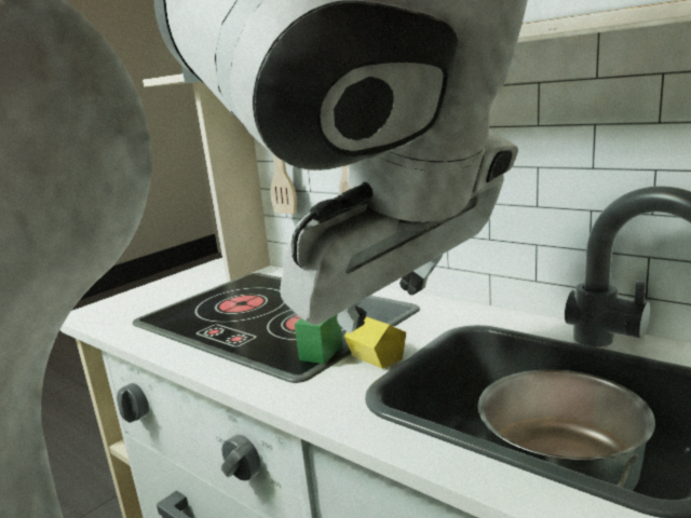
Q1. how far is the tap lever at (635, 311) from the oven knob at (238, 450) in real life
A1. about 13.8 inches

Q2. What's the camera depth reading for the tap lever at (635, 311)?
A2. about 18.9 inches

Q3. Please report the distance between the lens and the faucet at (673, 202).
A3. about 16.6 inches

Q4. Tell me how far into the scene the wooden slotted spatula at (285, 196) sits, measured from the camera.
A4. about 29.0 inches

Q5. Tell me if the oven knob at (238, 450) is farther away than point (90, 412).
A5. no

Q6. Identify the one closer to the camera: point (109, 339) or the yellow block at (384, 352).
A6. the yellow block at (384, 352)

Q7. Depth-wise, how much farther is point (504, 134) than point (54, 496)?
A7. about 11.7 inches

